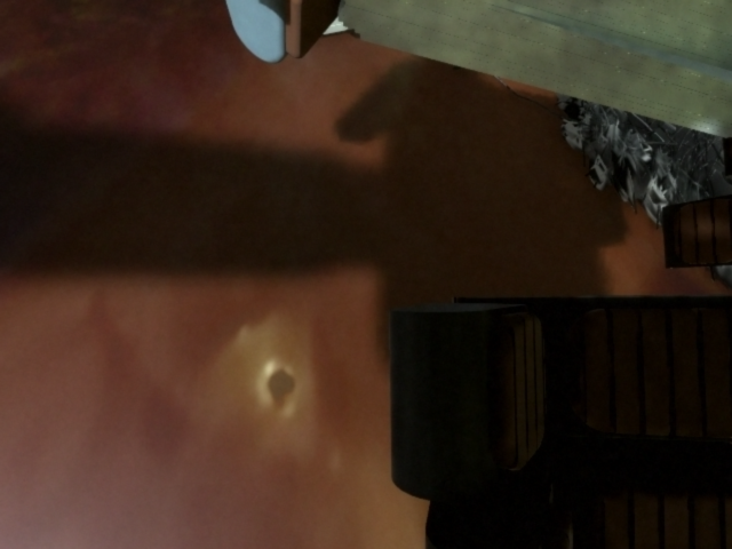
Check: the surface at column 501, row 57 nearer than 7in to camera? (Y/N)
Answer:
Y.
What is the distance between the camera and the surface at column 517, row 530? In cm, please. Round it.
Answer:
Roughly 4cm.
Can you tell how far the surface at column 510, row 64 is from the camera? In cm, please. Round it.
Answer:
It's roughly 10cm from the lens.
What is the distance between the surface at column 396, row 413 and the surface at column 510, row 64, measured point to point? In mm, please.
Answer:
The distance is about 89mm.
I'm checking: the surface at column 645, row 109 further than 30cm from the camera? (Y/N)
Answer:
N.
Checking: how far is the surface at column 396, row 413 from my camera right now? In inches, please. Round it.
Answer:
Approximately 2in.
